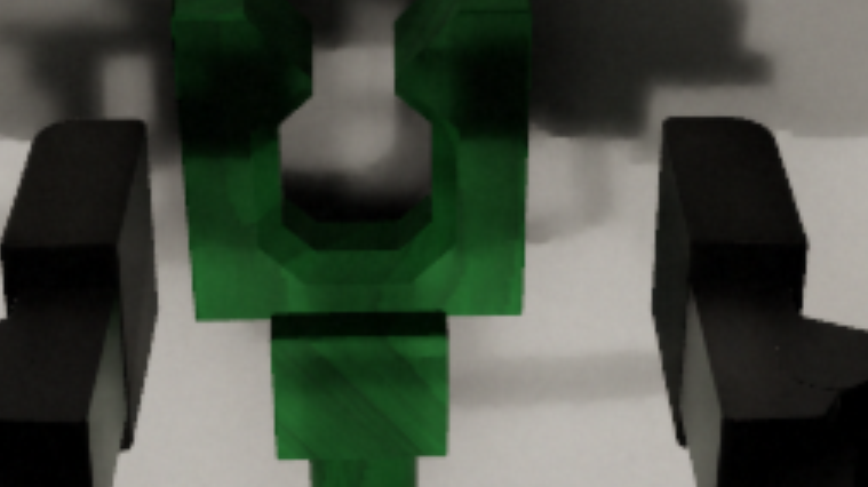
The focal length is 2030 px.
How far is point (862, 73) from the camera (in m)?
0.175
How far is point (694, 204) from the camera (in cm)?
14.3
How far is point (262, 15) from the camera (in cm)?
15.9
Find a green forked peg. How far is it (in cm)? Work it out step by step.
Location: (444, 262)
Opposite edges: (188, 226), (524, 226)
Span in pixels = 524 - 188 = 336 px
Real span ~ 2.8 cm
Distance from the camera = focal length * real span / span in pixels = 2030 * 2.8 / 336 = 16.9 cm
